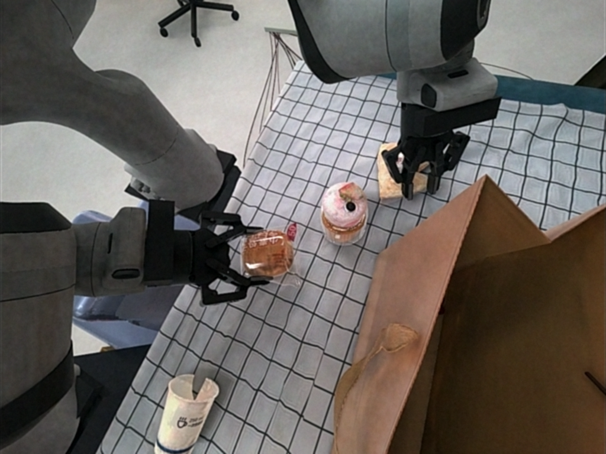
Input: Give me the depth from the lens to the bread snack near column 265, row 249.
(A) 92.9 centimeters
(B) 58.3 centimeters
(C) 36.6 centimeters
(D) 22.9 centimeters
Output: C
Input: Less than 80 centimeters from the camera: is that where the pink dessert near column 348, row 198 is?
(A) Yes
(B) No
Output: A
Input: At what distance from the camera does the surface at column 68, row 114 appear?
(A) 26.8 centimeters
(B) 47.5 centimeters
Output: A
